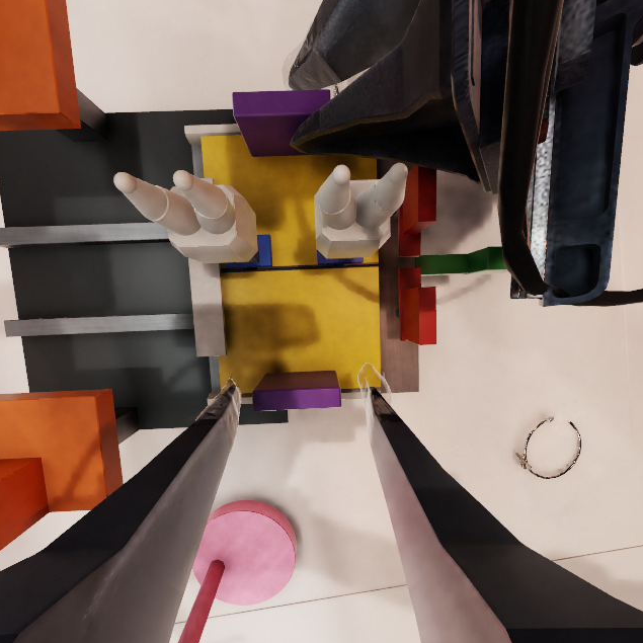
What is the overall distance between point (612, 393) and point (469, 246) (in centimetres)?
17.3

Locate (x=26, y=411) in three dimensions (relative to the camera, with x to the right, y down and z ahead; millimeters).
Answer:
(-116, 35, 90)

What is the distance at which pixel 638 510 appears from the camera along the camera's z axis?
0.202 m

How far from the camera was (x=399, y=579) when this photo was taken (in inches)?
7.99

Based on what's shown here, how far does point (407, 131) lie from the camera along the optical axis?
93 mm

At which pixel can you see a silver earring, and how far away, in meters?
[525,462], 0.186 meters

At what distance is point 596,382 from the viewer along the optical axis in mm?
192

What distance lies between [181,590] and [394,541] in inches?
7.93

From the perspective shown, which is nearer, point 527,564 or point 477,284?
point 527,564

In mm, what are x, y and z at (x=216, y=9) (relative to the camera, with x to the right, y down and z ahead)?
(-75, -221, 165)

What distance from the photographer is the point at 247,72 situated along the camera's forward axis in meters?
0.168

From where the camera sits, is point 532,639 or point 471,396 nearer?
point 532,639

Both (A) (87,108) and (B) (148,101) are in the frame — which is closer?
(A) (87,108)

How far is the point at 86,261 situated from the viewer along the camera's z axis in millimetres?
143

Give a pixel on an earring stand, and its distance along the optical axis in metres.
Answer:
(248, 536), 0.185 metres

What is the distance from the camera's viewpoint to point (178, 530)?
2.55 inches

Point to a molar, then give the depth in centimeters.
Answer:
(348, 210), 6.4 centimeters

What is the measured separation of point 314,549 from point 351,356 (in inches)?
7.55

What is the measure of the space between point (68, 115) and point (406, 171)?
0.125 meters

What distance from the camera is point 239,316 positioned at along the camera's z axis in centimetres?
12.6
